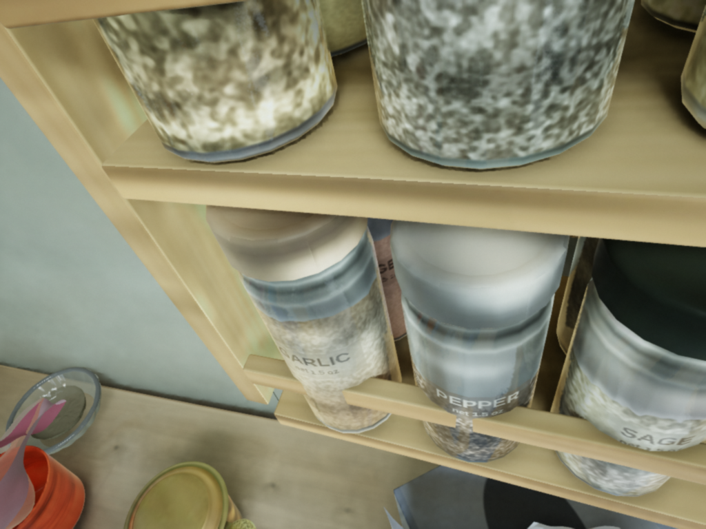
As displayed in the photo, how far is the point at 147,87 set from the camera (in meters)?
0.079

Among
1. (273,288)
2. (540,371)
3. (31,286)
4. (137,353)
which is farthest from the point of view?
(137,353)

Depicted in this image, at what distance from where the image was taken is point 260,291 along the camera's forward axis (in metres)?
0.120

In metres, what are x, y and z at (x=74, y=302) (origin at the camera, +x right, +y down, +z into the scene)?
(-0.221, 0.030, 0.366)

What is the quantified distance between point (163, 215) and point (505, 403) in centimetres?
11.3

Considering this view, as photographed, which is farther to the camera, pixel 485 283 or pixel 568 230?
pixel 485 283

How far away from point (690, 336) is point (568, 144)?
4.7cm

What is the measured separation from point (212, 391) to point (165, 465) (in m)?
0.073

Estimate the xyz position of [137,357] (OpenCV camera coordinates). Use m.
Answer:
(-0.198, 0.085, 0.421)

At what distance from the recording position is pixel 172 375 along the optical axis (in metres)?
0.434

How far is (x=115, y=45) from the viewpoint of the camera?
3.00 inches

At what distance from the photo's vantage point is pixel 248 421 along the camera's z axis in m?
0.425

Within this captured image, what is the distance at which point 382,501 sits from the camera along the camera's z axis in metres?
0.358

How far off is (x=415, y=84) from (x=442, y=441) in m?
0.132

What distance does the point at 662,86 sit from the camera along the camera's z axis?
82mm

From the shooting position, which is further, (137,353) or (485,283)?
(137,353)

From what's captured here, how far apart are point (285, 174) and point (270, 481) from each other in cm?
36.4

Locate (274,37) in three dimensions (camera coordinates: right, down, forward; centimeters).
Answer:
(-1.3, -3.7, 7.6)

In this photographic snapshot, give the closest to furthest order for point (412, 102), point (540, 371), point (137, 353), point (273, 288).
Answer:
1. point (412, 102)
2. point (273, 288)
3. point (540, 371)
4. point (137, 353)

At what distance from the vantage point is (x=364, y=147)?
0.086 m

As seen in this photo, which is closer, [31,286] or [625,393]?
[625,393]

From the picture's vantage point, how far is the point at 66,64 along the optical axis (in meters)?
0.100

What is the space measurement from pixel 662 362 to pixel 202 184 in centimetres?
10.3
